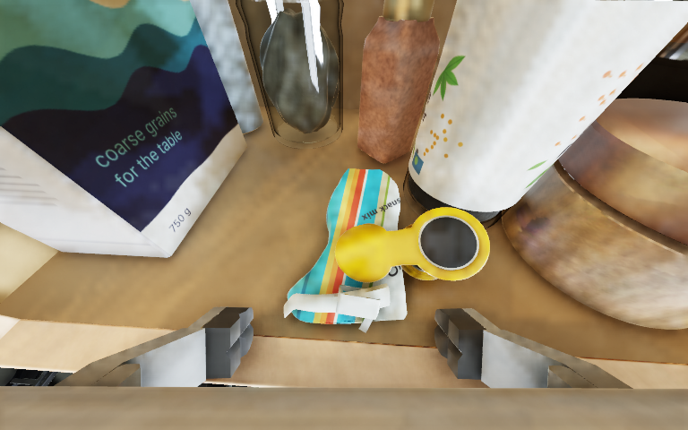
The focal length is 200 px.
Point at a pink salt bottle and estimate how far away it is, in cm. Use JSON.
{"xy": [389, 65], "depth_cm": 13.9}
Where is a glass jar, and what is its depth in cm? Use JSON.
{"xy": [292, 87], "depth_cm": 16.3}
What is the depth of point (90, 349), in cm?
9.3
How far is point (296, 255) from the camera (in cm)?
12.9
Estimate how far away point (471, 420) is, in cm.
3.0
